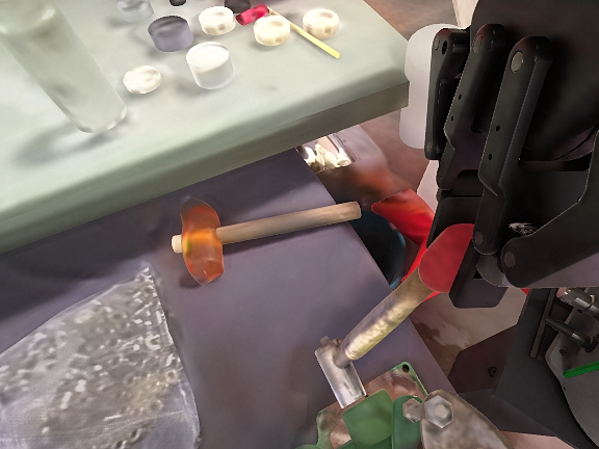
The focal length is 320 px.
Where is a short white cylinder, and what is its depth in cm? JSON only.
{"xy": [216, 57], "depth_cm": 44.4}
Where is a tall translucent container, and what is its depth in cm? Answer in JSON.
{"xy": [61, 72], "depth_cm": 35.9}
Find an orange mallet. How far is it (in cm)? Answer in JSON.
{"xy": [197, 244], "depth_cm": 47.4}
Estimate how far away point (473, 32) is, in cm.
12.4
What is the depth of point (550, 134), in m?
0.09
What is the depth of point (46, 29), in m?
0.33
